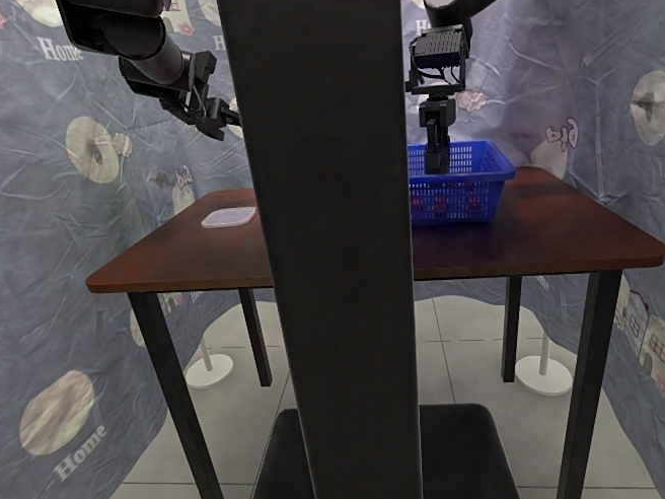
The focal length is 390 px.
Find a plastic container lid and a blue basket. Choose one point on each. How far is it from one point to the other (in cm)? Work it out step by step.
Plastic container lid: at (241, 218), depth ~ 95.0 cm
Blue basket: at (491, 162), depth ~ 87.0 cm
Difference in the image plane ~ 59.3 cm
Depth difference = 95.0 - 87.0 = 8.0 cm
Total distance = sqrt(difference in the image plane**2 + depth difference**2) = sqrt(59.3**2 + 8.0**2) = 59.8 cm
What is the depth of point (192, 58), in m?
0.75
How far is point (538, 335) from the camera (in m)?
1.56
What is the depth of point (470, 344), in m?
1.55
